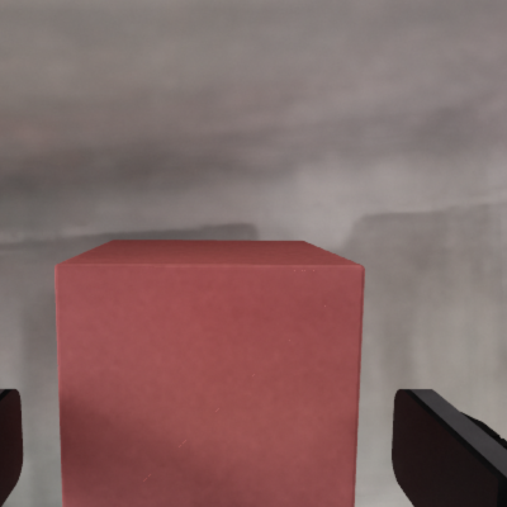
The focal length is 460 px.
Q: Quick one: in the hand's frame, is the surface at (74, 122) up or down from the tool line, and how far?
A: In the gripper's own frame, the vertical correction needed to align with the surface at (74, 122) is 73 mm up.
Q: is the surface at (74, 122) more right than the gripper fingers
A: No
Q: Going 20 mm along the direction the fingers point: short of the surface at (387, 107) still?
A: Yes
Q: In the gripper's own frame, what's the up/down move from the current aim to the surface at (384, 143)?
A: Viewed through the wrist-mounted camera, the surface at (384, 143) is displaced vertically from the gripper's boresight by 73 mm up.
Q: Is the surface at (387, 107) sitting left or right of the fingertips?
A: The lateral correction needed for the surface at (387, 107) is to the right.
